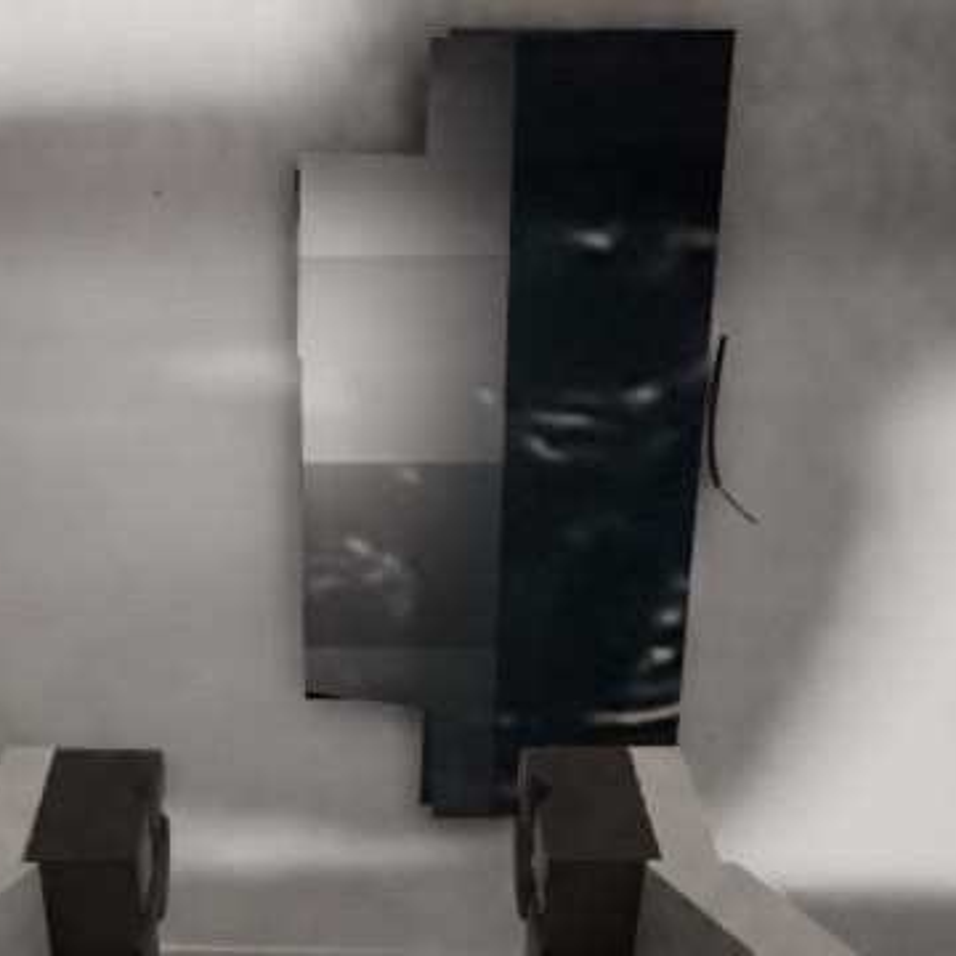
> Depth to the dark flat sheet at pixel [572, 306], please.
Approximately 24.5 cm
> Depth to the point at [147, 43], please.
Approximately 23.7 cm
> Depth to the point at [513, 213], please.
Approximately 23.9 cm
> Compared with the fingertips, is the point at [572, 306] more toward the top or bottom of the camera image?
Top
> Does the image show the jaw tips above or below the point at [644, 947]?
Above
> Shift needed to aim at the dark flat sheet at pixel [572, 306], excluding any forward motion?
Right by 4.2 cm; up by 0.3 cm
